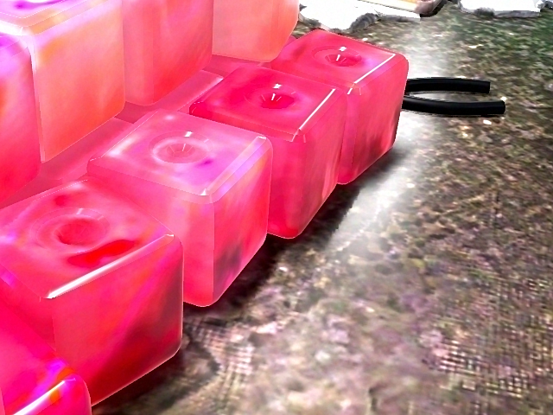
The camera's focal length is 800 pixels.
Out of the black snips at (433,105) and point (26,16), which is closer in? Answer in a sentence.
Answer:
Pretty sure it's point (26,16).
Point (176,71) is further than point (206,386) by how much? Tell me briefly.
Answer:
By about 2.2 inches.
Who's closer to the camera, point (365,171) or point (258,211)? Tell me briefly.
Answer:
Closer: point (258,211)
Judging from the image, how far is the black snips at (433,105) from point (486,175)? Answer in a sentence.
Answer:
That's roughly 2.6 inches.
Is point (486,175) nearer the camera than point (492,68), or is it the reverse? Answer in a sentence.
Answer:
Point (486,175) is nearer the lens.
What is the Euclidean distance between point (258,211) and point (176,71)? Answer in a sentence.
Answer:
I'd say 2.7 inches.
